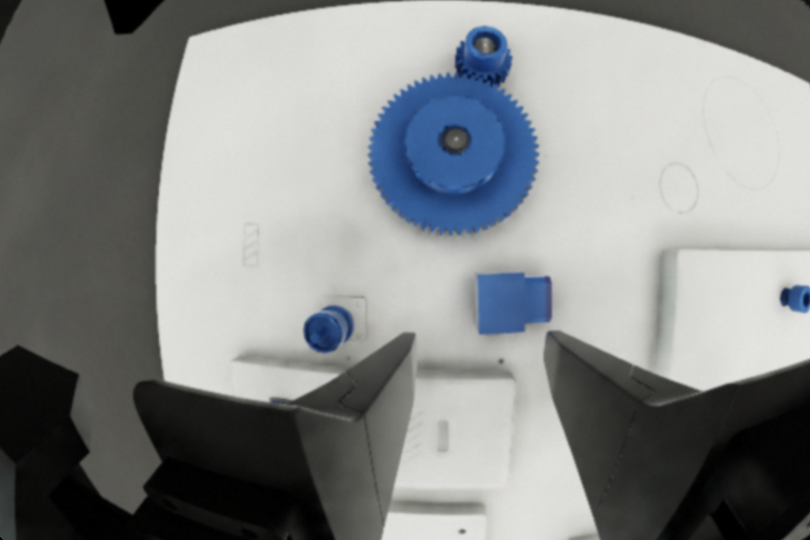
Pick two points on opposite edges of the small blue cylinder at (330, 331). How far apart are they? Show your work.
Physical size ≈ 1.3 cm
Opposite edges: (318, 311), (339, 346)
Size in pixels = sqrt((339 - 318)^2 + (346 - 311)^2) = 41 px
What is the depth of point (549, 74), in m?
0.138
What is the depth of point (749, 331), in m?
0.120
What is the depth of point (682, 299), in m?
0.121
